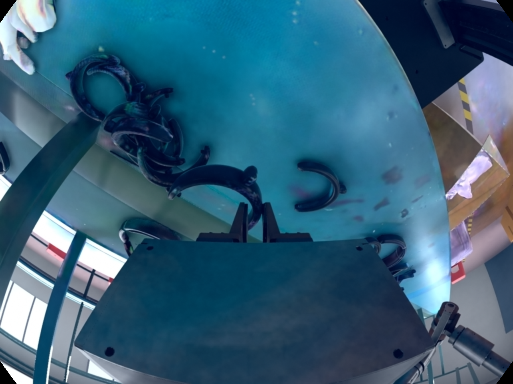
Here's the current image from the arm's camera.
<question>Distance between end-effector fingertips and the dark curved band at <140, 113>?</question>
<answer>0.16 metres</answer>
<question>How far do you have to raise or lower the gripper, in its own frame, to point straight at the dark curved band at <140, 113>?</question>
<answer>0.10 metres up</answer>
